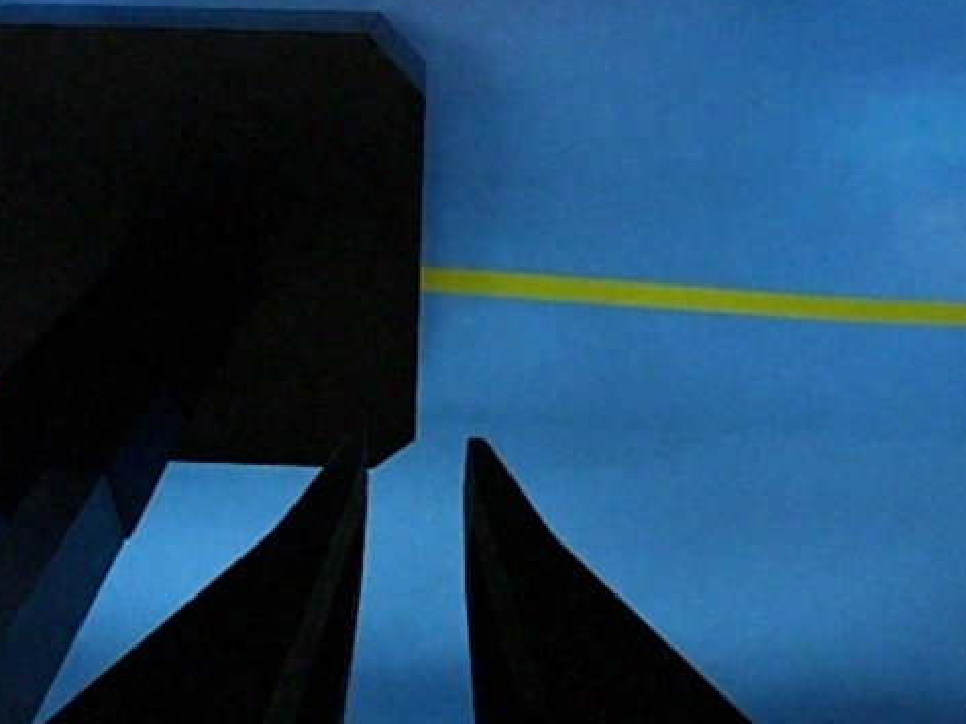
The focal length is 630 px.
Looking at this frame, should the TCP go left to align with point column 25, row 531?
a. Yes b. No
a. Yes
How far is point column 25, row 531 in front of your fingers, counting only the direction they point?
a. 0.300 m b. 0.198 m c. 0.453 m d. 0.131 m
b. 0.198 m
